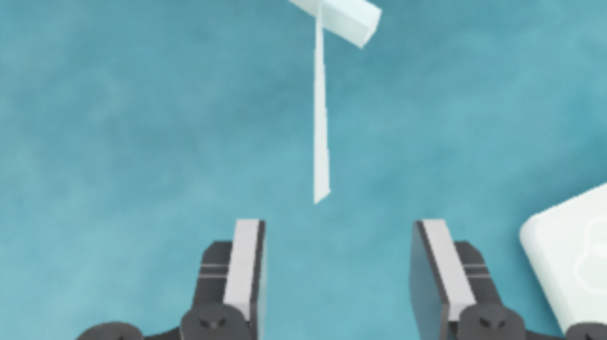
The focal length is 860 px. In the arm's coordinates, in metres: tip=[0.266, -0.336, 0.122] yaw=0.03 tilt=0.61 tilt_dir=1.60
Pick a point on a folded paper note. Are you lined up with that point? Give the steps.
Folded paper note: at (320, 142)
Going straight down, the gripper lands at: (320, 288)
Offset right in the image ≈ -0.003 m
Offset up in the image ≈ 0.041 m
Image right, in the arm's axes = (cos(yaw), sin(yaw)) = (cos(0.03), sin(0.03)) = (1.000, 0.030)
Image up, in the arm's axes = (-sin(yaw), cos(yaw)) = (-0.030, 1.000)
Move = offset right × image right + offset up × image up = -0.003 × (1.000, 0.030) + 0.041 × (-0.030, 1.000) = (-0.004, 0.041) m
Target = tip + move = (0.266, -0.336) + (-0.004, 0.041) = (0.262, -0.295) m
Length of the move = √((-0.004)² + 0.041²) = 0.041 m
Lined up (within 0.02 m)? 0.041 ≥ 0.02, so no
